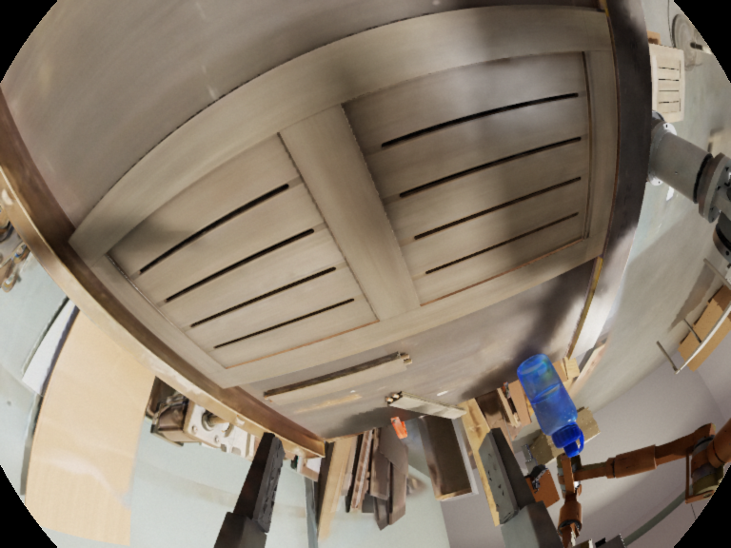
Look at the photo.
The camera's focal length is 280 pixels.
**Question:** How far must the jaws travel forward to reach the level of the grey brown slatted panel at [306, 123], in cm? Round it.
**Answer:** Approximately 20cm

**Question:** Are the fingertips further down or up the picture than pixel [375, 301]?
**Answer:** Down

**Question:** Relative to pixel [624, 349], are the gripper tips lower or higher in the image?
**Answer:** Lower

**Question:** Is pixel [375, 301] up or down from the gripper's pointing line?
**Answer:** Down

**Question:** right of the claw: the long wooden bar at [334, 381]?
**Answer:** Nope

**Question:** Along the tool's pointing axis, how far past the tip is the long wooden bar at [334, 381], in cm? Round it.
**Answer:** Approximately 32cm

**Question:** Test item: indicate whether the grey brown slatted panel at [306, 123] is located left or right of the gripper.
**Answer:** Left

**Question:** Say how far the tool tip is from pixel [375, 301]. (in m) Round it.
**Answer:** Approximately 0.28m

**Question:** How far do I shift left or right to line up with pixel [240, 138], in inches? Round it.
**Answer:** 5in to the left

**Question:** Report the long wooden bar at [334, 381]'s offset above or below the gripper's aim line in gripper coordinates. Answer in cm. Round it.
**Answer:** 27cm down

